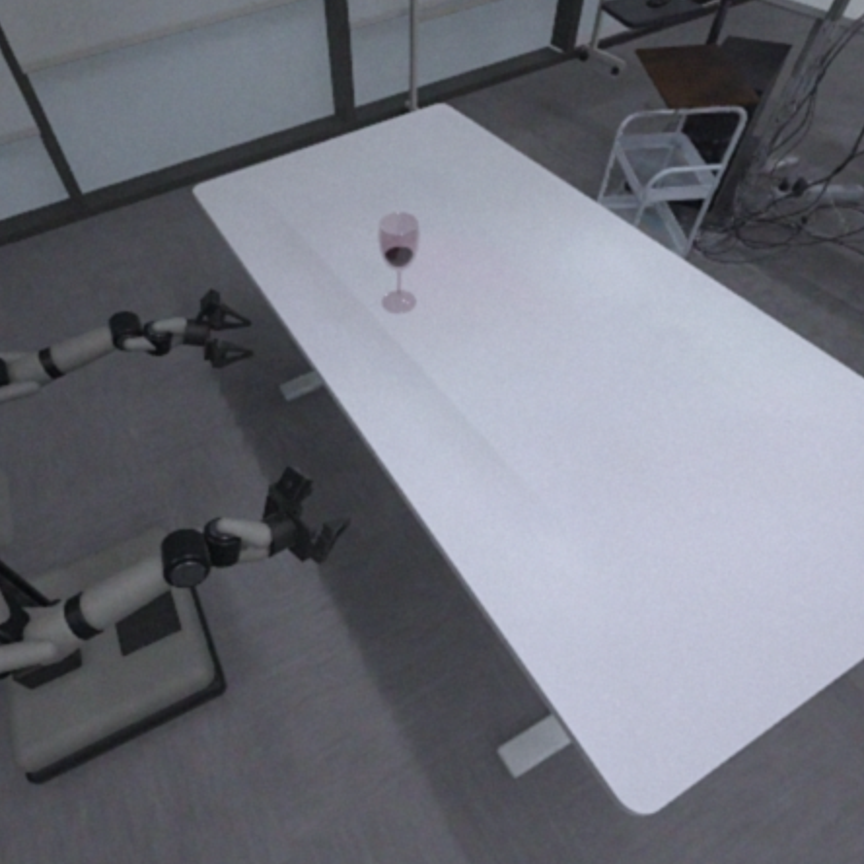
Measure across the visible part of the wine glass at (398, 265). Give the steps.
True size ≈ 20.4 cm
Opposite edges: (398, 212), (398, 313)
Apparent size = 313 − 212 = 101 px
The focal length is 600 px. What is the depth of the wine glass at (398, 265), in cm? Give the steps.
Depth = focal length × true size / apparent size = 600 × 20.4 / 101 = 121.2 cm
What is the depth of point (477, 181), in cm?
154.5
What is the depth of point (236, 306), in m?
2.51
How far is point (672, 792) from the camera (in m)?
0.71
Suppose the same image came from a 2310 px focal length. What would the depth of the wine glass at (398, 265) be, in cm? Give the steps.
Depth = focal length × true size / apparent size = 2310 × 20.4 / 101 = 466.6 cm
